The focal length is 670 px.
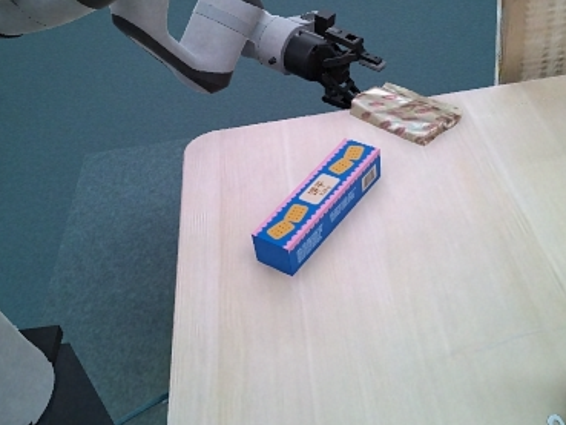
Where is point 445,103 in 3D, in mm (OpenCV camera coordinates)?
(247, -166, 1003)

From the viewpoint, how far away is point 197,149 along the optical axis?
101.6cm

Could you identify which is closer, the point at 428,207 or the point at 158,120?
the point at 428,207

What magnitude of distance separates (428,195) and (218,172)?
302 millimetres

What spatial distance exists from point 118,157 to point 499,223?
69.83 inches

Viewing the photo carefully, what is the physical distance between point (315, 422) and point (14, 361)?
0.30m

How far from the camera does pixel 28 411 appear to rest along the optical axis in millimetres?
680

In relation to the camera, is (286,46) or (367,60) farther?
(286,46)

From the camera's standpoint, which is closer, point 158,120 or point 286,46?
point 286,46

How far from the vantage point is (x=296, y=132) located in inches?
39.87

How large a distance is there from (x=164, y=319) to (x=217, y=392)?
1.11 m

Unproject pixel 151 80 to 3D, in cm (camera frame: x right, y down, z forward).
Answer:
(-54.3, -54.3, 274.0)

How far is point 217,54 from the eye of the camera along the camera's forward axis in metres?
1.05

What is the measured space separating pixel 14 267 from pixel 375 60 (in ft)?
4.66

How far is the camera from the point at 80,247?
202.9cm

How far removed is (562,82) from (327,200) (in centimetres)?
46.5

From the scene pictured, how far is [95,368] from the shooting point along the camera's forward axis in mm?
1684

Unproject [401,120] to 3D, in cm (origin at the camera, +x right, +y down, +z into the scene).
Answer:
(17.4, -13.6, 97.4)

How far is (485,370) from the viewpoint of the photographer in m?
0.66

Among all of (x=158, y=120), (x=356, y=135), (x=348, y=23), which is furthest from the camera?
(x=348, y=23)

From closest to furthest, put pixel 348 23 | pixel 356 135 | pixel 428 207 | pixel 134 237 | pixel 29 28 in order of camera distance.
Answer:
pixel 29 28, pixel 428 207, pixel 356 135, pixel 134 237, pixel 348 23

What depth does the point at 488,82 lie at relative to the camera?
2.39m

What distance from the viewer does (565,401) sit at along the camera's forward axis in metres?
0.63
